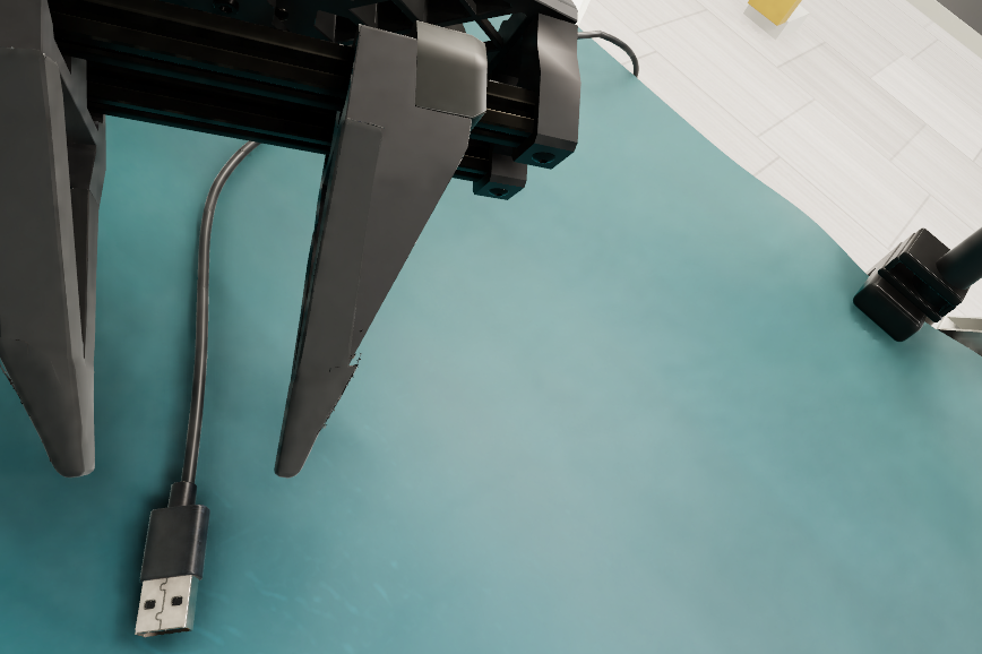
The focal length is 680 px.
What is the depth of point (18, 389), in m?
0.124
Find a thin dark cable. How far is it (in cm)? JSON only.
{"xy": [199, 373], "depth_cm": 19.9}
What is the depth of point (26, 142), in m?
0.111
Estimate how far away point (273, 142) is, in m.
0.167
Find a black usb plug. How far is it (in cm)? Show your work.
Position in the image: (186, 544)
Opposite edges: (161, 634), (186, 482)
Apparent size = √((186 - 161)² + (634 - 482)²) = 154 px
Physical size ≈ 3.8 cm
Distance from the camera = focal length · physical size / apparent size = 680 · 3.8 / 154 = 16.8 cm
